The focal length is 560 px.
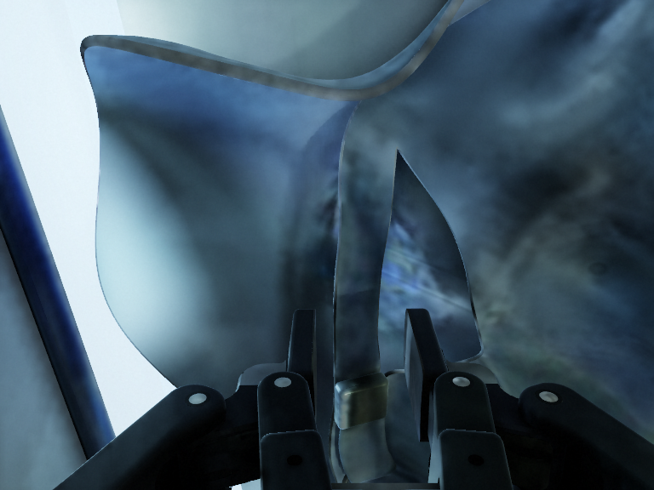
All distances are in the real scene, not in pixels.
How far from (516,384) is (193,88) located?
0.457ft

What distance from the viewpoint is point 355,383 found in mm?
184

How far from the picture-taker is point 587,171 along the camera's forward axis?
0.475 feet

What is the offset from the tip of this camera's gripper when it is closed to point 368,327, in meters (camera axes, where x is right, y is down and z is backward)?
(0.003, -0.001, -0.007)

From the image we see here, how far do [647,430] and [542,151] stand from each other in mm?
105

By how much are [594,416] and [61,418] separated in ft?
0.62

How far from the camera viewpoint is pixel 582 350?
0.18 meters

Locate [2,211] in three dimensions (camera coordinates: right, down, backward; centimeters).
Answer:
(-11.1, -1.2, -19.3)

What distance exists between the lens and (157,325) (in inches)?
9.03

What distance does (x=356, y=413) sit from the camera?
0.611ft

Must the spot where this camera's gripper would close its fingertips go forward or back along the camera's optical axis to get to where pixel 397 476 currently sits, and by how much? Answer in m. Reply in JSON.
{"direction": "forward", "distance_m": 0.024}

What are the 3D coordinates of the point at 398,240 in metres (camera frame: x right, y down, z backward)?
(0.026, -0.002, -0.199)

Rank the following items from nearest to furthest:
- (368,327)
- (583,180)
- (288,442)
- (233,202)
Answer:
(288,442)
(583,180)
(368,327)
(233,202)

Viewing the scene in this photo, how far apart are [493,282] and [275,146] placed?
81 mm

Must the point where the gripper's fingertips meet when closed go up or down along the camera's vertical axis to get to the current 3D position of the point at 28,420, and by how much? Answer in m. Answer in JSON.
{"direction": "down", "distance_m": 0.035}

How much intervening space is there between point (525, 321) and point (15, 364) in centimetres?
17.5

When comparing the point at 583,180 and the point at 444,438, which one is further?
the point at 583,180

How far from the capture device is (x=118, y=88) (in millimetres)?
179

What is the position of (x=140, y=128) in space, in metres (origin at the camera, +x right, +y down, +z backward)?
(-0.065, -0.040, -0.194)

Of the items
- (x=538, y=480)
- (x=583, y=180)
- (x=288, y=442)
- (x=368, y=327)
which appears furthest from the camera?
(x=368, y=327)

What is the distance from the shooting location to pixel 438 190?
0.17 metres

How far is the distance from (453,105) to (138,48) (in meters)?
0.08

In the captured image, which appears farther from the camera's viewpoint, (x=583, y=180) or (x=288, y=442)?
(x=583, y=180)

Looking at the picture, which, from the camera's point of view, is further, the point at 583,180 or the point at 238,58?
the point at 238,58

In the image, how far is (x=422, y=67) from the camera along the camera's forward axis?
162 mm

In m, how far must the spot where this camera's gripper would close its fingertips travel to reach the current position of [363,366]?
0.02

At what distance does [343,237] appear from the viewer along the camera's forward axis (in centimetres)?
16.7
